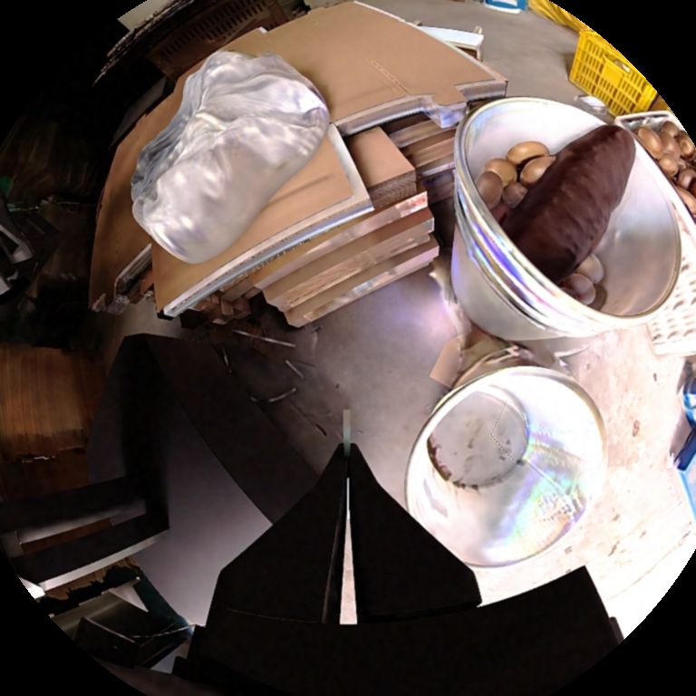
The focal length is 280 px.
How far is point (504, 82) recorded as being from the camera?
21.2 cm

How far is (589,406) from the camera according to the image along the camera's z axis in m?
0.236

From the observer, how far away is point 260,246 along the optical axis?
27.9 centimetres

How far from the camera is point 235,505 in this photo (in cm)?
36.1

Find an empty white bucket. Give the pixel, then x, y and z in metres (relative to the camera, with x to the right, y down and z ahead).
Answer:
[546, 473], at (0.336, 0.212, 0.349)

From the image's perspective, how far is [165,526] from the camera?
398 millimetres

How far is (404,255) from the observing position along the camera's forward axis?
0.442 meters

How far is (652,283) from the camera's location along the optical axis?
0.175 metres

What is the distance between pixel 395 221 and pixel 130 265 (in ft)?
1.483

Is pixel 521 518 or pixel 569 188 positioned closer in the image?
pixel 569 188

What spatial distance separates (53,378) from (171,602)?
893 mm

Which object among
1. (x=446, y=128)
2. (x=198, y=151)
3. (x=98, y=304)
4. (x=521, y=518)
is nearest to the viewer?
(x=198, y=151)

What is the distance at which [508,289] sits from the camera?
250 mm

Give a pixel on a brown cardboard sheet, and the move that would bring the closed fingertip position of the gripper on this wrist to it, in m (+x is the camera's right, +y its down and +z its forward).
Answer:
[365,62], offset (0.028, -0.490, 0.160)

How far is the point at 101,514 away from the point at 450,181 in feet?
3.236

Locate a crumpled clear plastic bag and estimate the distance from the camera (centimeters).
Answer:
(183, 173), 20.3 centimeters

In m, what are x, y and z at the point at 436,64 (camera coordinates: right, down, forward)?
(0.129, -0.415, 0.237)

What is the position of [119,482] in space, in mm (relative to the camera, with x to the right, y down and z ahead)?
(-476, 280, 388)

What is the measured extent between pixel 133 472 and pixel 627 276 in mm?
973

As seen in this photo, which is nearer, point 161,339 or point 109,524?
point 161,339
